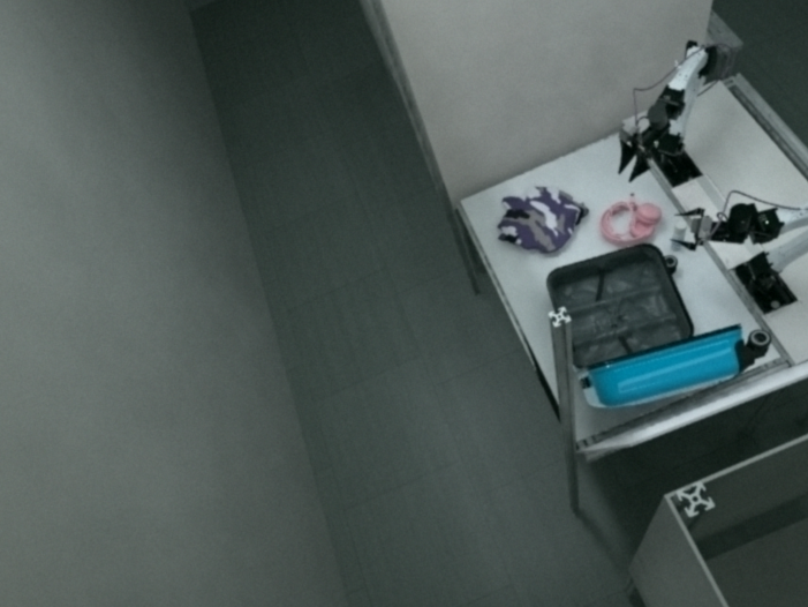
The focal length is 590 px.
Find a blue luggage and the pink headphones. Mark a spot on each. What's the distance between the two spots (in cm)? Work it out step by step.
Blue luggage: pixel (611, 311), depth ≈ 202.2 cm
Pink headphones: pixel (646, 222), depth ≈ 209.6 cm
Gap in the image plane ≈ 35.4 cm
Depth gap = 209.6 - 202.2 = 7.4 cm
Straight-line distance = √(gap in the image plane² + depth gap²) = √(35.4² + 7.4²) = 36.2 cm
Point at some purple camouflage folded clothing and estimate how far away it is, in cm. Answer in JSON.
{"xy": [544, 220], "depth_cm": 220.1}
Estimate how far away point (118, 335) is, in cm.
172.0
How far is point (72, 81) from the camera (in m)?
2.124
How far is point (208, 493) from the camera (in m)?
1.833
